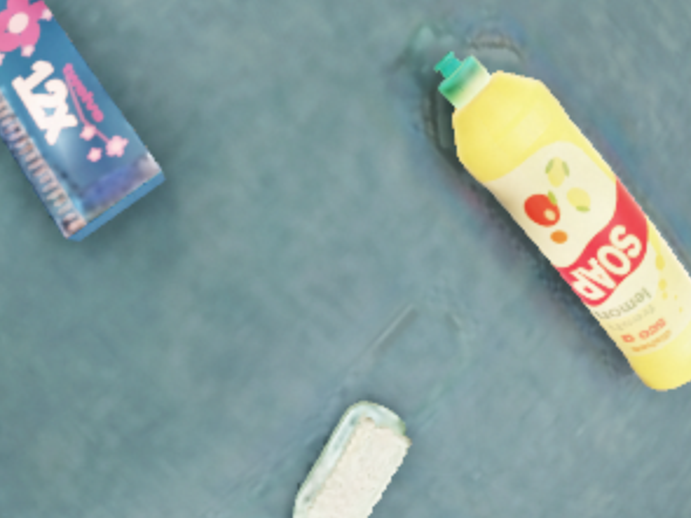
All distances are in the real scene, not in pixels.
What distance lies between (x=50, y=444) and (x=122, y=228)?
0.396ft

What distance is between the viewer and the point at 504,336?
0.351 m

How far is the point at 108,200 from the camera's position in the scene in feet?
0.872

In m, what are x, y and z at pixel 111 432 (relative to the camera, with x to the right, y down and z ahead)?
(-0.115, 0.092, 0.301)

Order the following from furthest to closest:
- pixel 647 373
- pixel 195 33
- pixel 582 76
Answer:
pixel 582 76 → pixel 647 373 → pixel 195 33

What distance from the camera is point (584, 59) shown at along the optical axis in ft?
1.197

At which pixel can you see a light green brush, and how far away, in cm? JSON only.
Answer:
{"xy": [361, 472], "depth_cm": 31.0}

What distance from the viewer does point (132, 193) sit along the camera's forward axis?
27.0 cm

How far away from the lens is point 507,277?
35.1cm

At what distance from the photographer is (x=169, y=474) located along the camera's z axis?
1.012ft

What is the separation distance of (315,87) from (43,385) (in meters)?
0.211

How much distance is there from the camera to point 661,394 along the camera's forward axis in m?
0.381

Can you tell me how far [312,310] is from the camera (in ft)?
1.065

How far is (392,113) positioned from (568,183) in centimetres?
10.1

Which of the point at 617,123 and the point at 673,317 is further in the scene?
the point at 617,123

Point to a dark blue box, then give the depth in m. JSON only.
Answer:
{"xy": [55, 137], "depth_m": 0.259}

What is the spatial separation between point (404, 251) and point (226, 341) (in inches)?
4.07

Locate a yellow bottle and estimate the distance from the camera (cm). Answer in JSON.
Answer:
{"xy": [549, 198], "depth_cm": 30.0}

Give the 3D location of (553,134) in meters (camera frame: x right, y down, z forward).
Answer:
(0.103, -0.056, 0.292)
